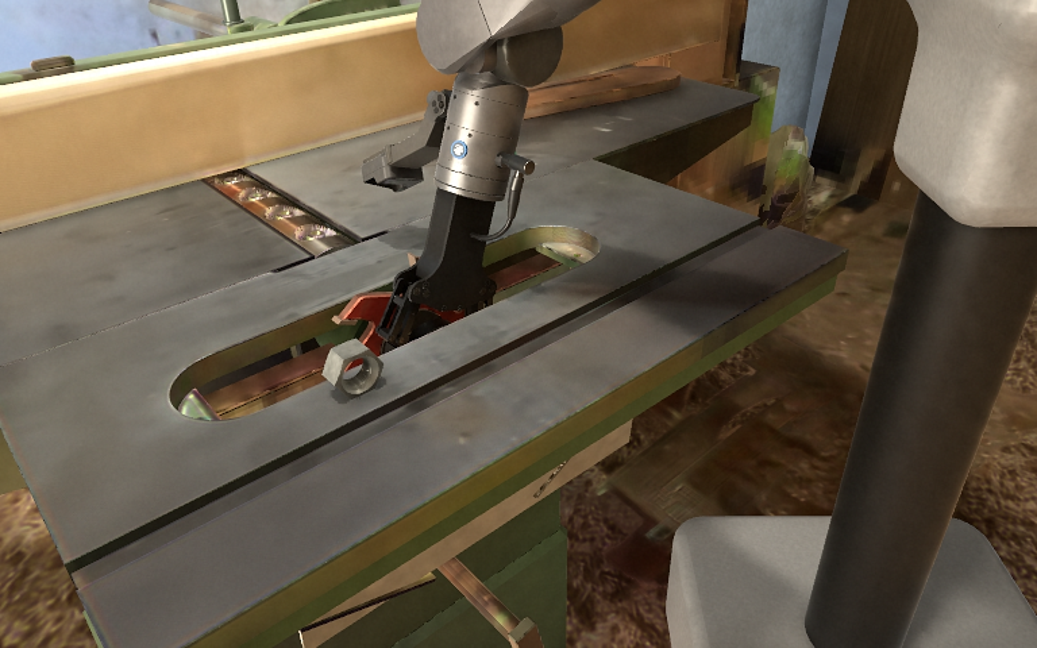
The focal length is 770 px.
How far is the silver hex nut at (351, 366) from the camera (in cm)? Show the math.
True span ≈ 4.1 cm
Edge pixels: (330, 349), (375, 387)
Span in pixels = √((375 − 330)² + (387 − 349)²) = 59 px
Depth = focal length × true span / span in pixels = 770 × 4.1 / 59 = 53.5 cm
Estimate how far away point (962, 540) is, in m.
1.26
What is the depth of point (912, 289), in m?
0.79
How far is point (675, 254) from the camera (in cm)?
68.9
